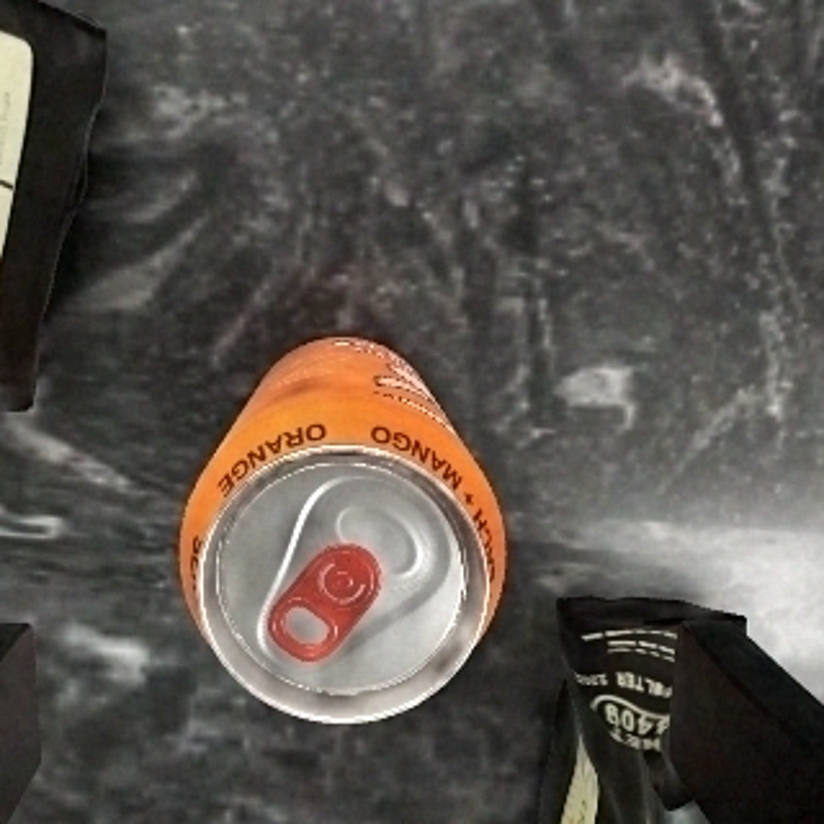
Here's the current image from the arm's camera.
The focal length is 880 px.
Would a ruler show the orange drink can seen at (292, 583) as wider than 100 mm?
nope
